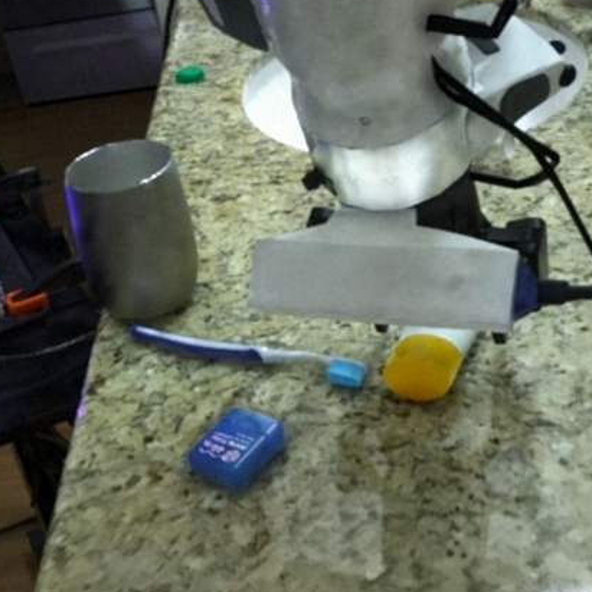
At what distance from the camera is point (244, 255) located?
2.747ft

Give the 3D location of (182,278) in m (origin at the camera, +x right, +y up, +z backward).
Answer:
(-0.083, 0.012, -0.766)

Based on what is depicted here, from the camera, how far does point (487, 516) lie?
0.569 m

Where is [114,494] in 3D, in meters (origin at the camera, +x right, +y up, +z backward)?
(-0.109, -0.119, -0.621)

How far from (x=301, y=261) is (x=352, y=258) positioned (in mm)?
26

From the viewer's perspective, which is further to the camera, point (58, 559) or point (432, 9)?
point (58, 559)

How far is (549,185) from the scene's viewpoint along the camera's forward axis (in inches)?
34.03

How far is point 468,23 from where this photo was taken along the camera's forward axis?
0.449 m

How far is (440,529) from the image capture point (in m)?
0.566

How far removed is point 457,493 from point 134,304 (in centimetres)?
29.0

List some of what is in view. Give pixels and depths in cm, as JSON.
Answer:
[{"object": "blue toothbrush", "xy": [337, 372], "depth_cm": 67.5}, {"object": "blue floss box", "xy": [249, 441], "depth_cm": 61.9}, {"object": "silver metal cup", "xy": [124, 275], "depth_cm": 74.6}]

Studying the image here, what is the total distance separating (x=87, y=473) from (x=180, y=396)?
86 millimetres

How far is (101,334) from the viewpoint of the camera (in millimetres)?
771

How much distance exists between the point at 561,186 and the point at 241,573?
0.839 feet

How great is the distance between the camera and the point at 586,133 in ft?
3.053

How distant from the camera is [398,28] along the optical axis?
1.482 ft

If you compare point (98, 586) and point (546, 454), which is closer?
point (98, 586)
